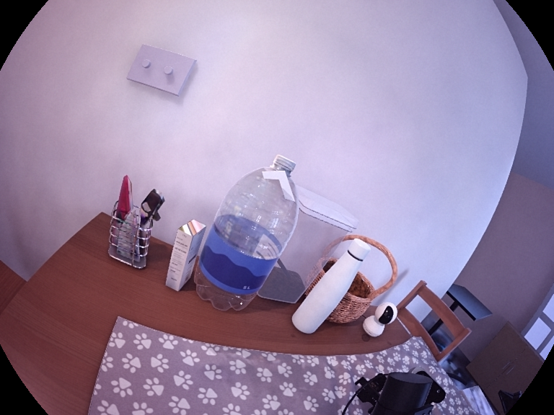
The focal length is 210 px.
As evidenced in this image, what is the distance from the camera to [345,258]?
409mm

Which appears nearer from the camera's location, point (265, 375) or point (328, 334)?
point (265, 375)

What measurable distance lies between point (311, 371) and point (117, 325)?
0.371 metres

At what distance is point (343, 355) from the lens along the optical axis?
1.327 feet

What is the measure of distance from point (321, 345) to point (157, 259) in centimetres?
43.7

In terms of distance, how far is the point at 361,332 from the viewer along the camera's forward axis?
0.520m

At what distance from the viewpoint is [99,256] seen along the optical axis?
33.6 centimetres

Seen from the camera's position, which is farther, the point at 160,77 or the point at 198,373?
the point at 160,77

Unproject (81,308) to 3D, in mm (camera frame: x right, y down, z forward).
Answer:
(-327, 168, 219)

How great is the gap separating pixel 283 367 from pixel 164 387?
22.3 cm

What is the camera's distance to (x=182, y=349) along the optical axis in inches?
10.79

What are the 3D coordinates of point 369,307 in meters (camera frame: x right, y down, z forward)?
(0.343, 0.369, 0.676)

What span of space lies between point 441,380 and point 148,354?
0.794 m

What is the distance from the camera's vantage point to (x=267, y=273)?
39.8 centimetres

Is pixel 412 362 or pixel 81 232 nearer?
pixel 81 232

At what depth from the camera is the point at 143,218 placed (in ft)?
1.244

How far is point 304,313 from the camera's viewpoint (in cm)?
43.9
